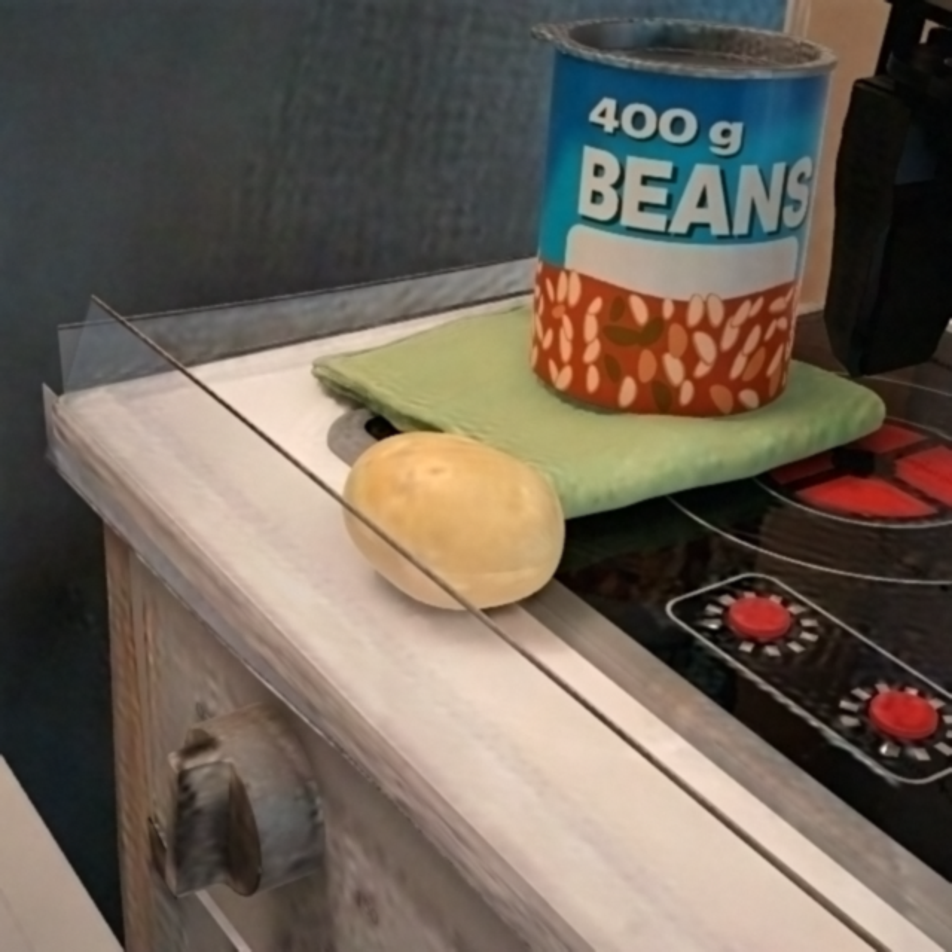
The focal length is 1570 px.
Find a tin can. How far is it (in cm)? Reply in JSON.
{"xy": [638, 155], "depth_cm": 34.2}
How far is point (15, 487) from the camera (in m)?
0.489
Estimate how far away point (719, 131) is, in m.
0.337
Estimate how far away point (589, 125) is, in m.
0.347
